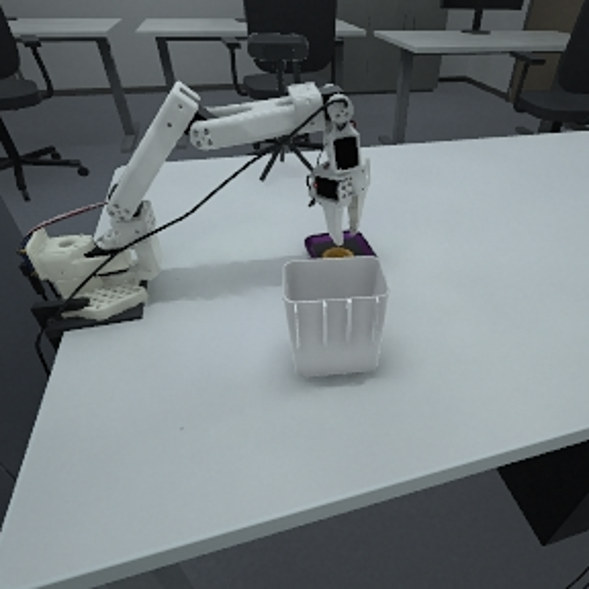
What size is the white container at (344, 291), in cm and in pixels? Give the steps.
True span ≈ 11.5 cm
Edge pixels: (334, 258), (341, 373)
Span in pixels = √((341 − 334)² + (373 − 258)²) = 115 px
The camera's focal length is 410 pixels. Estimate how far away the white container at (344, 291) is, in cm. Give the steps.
Depth = focal length × true span / span in pixels = 410 × 11.5 / 115 = 41.0 cm
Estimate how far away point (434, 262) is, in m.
0.572
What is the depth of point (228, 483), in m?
0.321
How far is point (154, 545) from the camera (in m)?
0.286
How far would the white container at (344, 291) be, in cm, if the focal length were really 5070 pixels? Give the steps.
Depth = focal length × true span / span in pixels = 5070 × 11.5 / 115 = 507.0 cm
